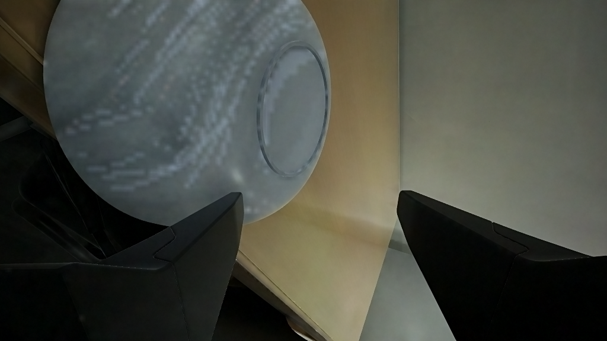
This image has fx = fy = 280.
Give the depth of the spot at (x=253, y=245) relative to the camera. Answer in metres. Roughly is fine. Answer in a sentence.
The spot at (x=253, y=245) has a depth from the camera of 0.26 metres.
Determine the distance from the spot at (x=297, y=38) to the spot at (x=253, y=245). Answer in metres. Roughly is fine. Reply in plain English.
Straight-line distance, the spot at (x=297, y=38) to the spot at (x=253, y=245): 0.19 metres.
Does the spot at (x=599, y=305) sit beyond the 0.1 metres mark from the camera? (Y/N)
N.
